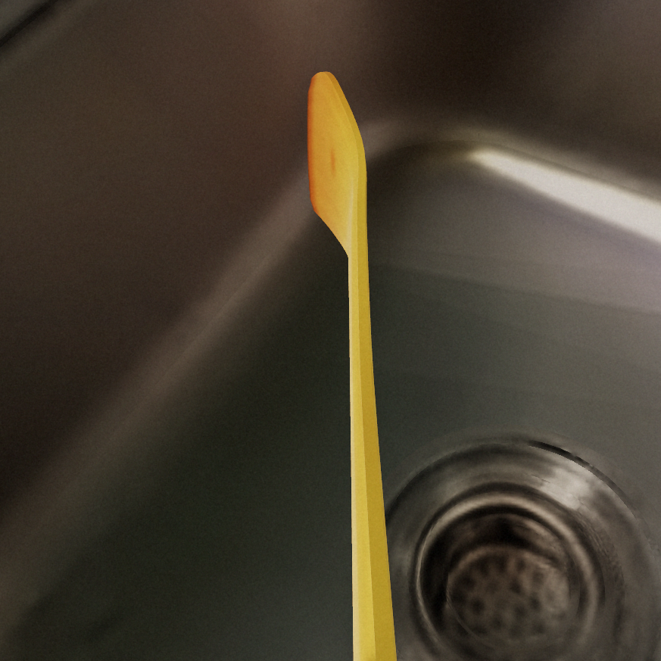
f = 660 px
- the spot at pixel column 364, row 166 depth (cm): 23.0
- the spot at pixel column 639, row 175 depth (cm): 30.3
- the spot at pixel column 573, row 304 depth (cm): 29.8
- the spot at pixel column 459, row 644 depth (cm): 26.0
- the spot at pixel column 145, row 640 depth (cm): 25.9
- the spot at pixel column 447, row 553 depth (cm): 28.2
